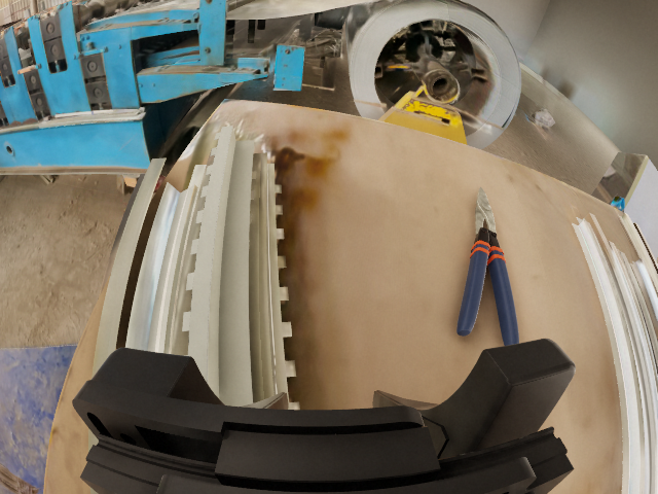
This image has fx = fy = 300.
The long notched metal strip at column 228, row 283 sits 22.1 centimeters from the camera.
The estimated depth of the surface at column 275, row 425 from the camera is 3.5 centimeters.
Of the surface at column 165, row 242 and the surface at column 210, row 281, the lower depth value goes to the surface at column 210, row 281.
